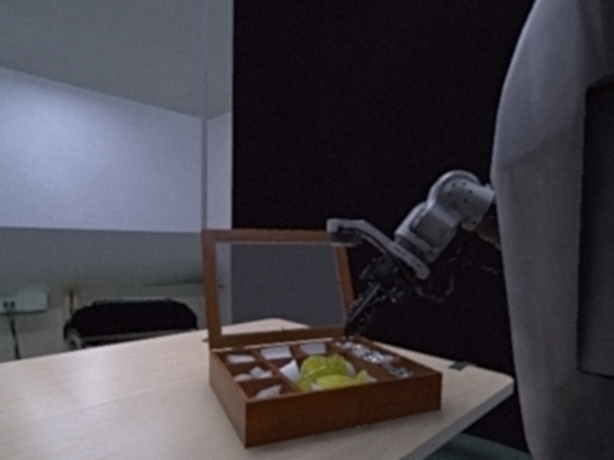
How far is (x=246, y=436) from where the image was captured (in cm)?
37.3

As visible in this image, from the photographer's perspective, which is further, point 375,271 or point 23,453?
point 375,271

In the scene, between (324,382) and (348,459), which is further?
(324,382)

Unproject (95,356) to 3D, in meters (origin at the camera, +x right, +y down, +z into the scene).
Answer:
(-0.383, 0.230, 0.661)

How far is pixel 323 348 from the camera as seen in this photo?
61.8 centimetres

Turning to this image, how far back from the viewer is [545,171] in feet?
0.583

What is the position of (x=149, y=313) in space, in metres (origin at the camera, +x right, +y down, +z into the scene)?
(-0.737, 0.397, 1.739)

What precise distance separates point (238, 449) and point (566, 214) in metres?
0.357

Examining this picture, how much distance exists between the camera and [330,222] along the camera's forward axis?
503 millimetres

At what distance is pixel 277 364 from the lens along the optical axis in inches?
20.49

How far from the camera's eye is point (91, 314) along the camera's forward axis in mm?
1622

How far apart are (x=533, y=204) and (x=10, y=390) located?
649mm

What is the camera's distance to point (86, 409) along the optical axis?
45.0cm

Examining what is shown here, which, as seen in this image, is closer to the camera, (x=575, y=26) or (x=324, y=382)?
(x=575, y=26)

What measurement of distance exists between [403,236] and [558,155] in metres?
0.326

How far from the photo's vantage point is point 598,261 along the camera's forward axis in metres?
0.164

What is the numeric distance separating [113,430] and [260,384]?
16.9cm
